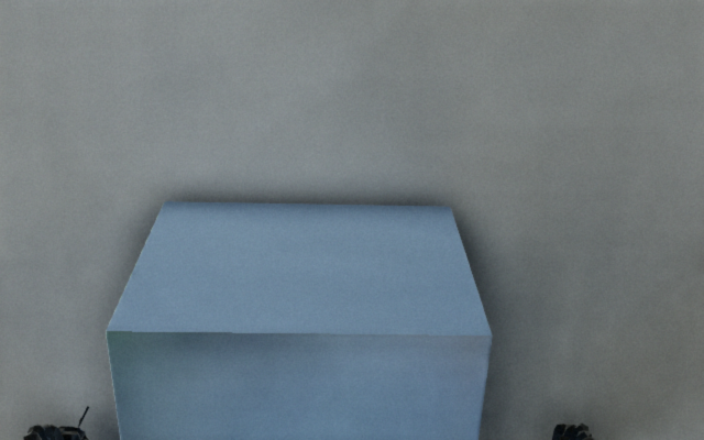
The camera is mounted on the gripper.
Question: distance from camera to pixel (441, 110)?
Answer: around 3.3 inches

Question: What depth does the camera see pixel (268, 4) at?
Answer: around 3.1 inches

Question: Let me know the depth of pixel (400, 200).
Answer: around 3.5 inches

Question: How far away from the viewer does pixel (537, 355) sit?
Answer: around 3.9 inches

Question: If I'm looking through this camera, how far away is pixel (488, 371)?
Answer: around 3.9 inches

Question: Along the viewing direction, how far away is pixel (614, 113)?
Answer: around 3.3 inches

Question: At what distance from the camera does pixel (669, 194) appear?
Answer: around 3.5 inches

